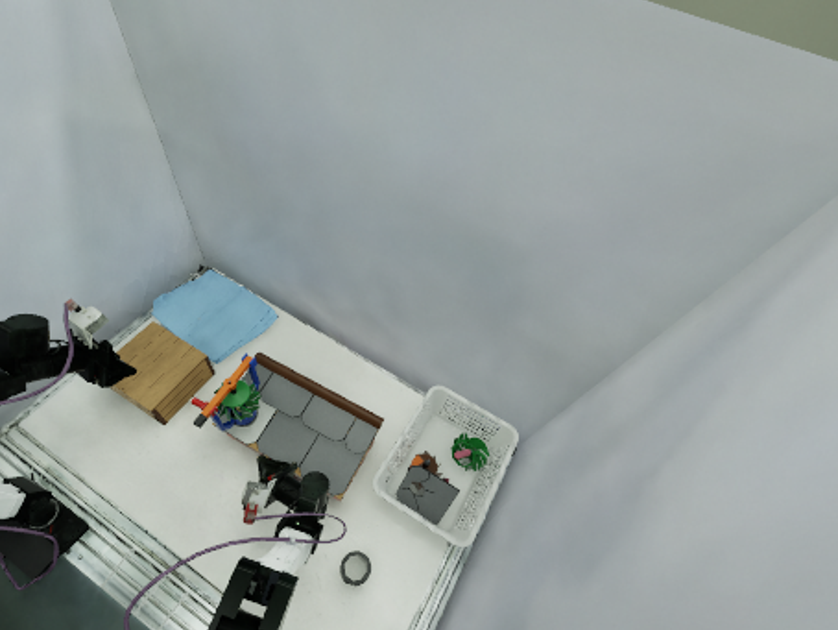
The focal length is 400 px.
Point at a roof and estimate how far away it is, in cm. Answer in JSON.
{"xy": [355, 424], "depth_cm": 98.0}
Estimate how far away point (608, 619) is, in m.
0.42
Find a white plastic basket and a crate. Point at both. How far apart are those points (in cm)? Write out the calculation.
White plastic basket: at (425, 436), depth ≈ 113.9 cm
Crate: at (159, 364), depth ≈ 106.8 cm
Difference across the image ≈ 74.7 cm
Depth difference = 113.9 - 106.8 = 7.1 cm
Straight-line distance = √(difference across the image² + depth difference²) = √(74.7² + 7.1²) = 75.0 cm
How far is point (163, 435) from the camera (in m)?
1.08
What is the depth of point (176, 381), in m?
1.05
